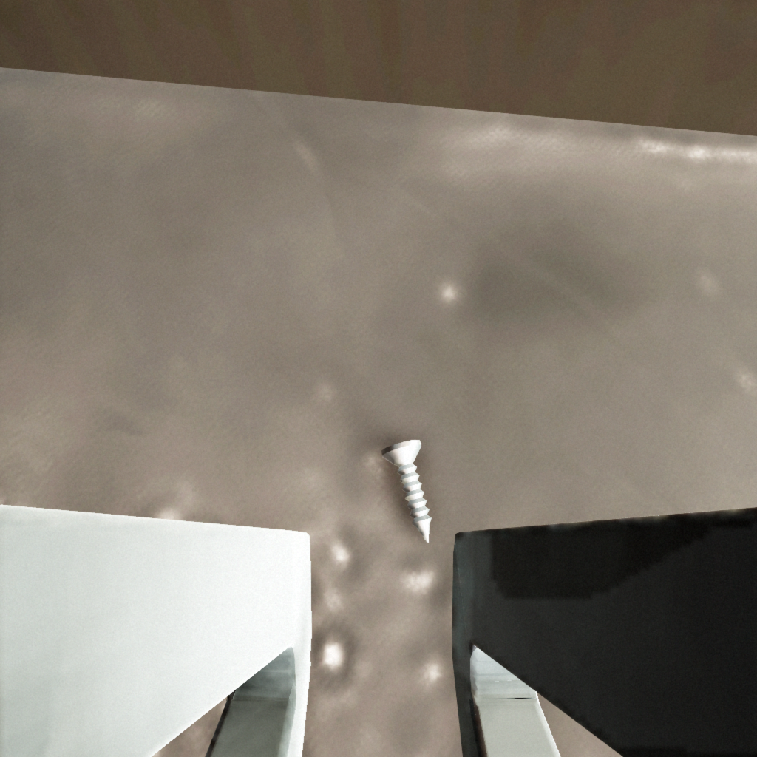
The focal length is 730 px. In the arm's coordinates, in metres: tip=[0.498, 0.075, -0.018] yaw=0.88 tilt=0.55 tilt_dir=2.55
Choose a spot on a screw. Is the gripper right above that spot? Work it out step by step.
Screw: at (409, 479)
Where the gripper would land: (394, 618)
Gap right in the image ≈ 0.003 m
Gap up in the image ≈ 0.021 m
Image right, in the arm's axes = (cos(yaw), sin(yaw)) = (cos(0.88), sin(0.88)) = (0.637, 0.771)
Image up, in the arm's axes = (-sin(yaw), cos(yaw)) = (-0.771, 0.637)
Move = gap right × image right + gap up × image up = 0.003 × (0.637, 0.771) + 0.021 × (-0.771, 0.637) = (-0.014, 0.016) m
Goal = tip + move = (0.498, 0.075) + (-0.014, 0.016) = (0.484, 0.091) m
Distance to move = √((-0.014)² + 0.016²) = 0.021 m
Lined up (within 0.02 m)? 0.021 ≥ 0.02, so no
